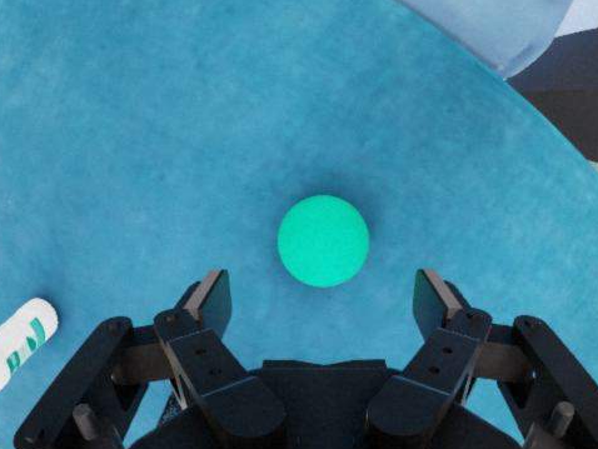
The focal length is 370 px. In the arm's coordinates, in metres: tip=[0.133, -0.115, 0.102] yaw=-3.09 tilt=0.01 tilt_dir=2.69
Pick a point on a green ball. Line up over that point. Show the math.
Green ball: pixel (319, 239)
Going straight down, the gripper lands at: (320, 251)
Gap right in the picture ≈ -0.001 m
Gap up in the picture ≈ 0.006 m
Picture right, in the arm's axes = (cos(yaw), sin(yaw)) = (cos(-3.09), sin(-3.09)) = (-0.999, -0.052)
Picture up, in the arm's axes = (-sin(yaw), cos(yaw)) = (0.052, -0.999)
Move = gap right × picture right + gap up × picture up = -0.001 × (-0.999, -0.052) + 0.006 × (0.052, -0.999) = (0.001, -0.006) m
Goal = tip + move = (0.133, -0.115) + (0.001, -0.006) = (0.134, -0.121) m
Distance to move = √(0.001² + (-0.006)²) = 0.006 m
Lined up before the move (within 0.02 m)? 0.006 < 0.02, so yes
